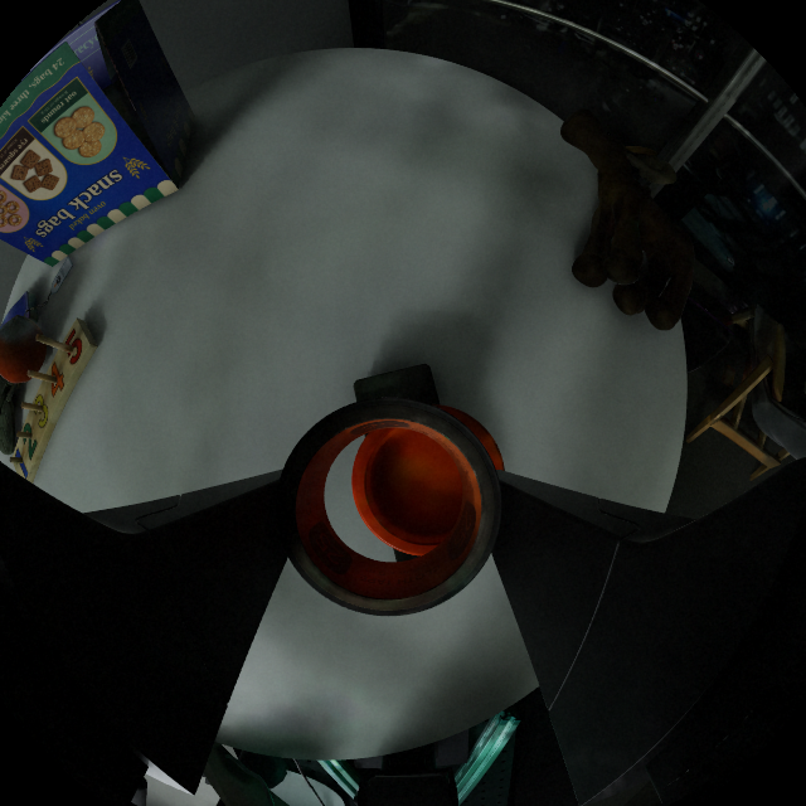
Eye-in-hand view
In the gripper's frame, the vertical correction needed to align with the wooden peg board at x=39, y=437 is 3.9cm down.
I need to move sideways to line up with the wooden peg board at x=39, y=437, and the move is 39.5cm to the left.
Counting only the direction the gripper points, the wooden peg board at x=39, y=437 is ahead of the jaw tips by 13.6cm.
